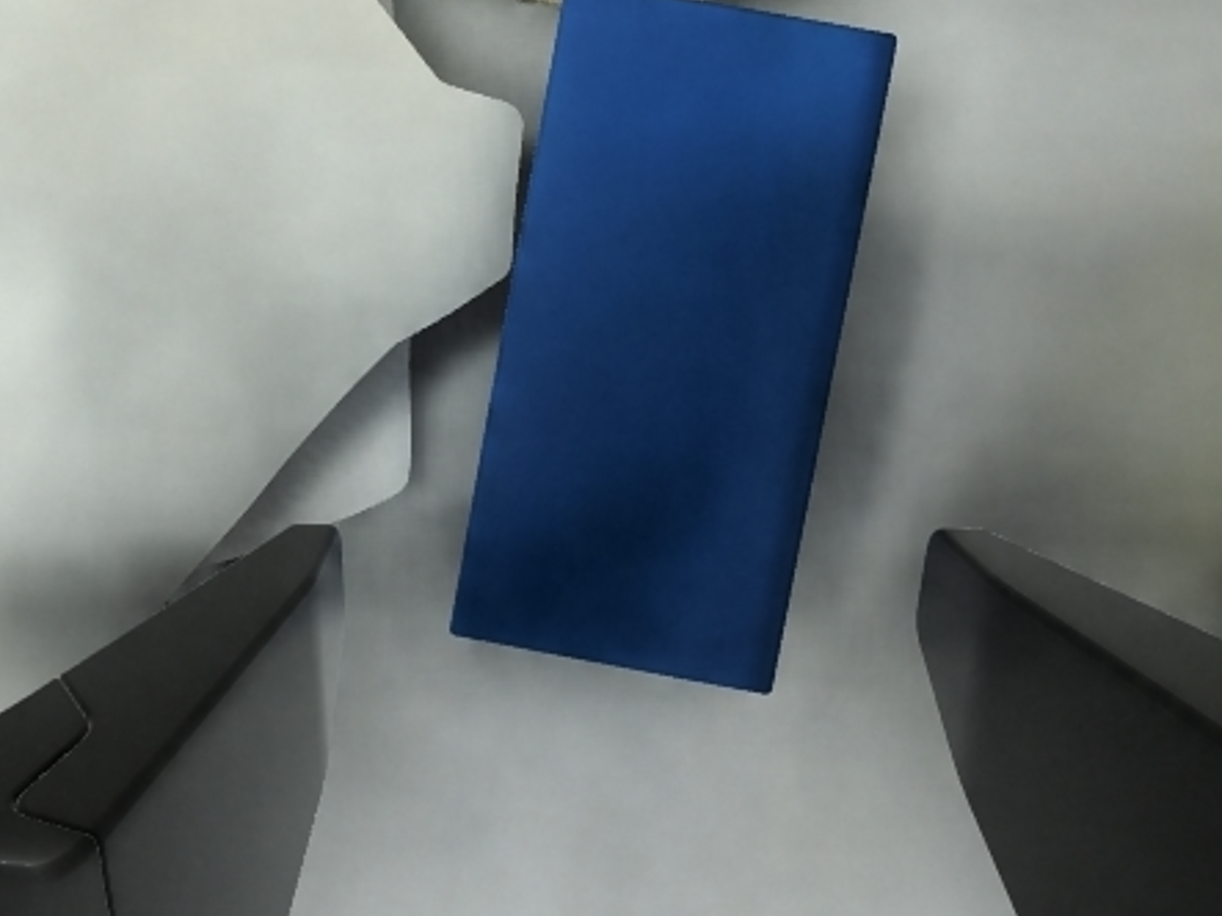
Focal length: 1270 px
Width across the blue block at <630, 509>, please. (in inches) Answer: 1.2
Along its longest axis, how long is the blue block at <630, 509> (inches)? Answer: 2.3
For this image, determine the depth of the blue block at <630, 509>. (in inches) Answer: 4.5
